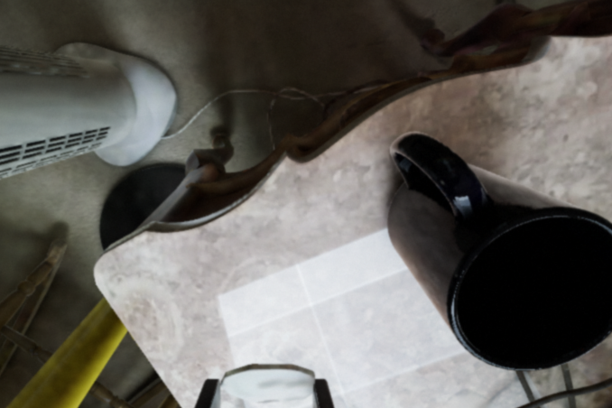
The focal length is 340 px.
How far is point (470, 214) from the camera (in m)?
0.155
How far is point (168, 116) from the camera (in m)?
0.746
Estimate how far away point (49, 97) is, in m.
0.434
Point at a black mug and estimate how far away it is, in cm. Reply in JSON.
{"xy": [499, 267], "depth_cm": 22.2}
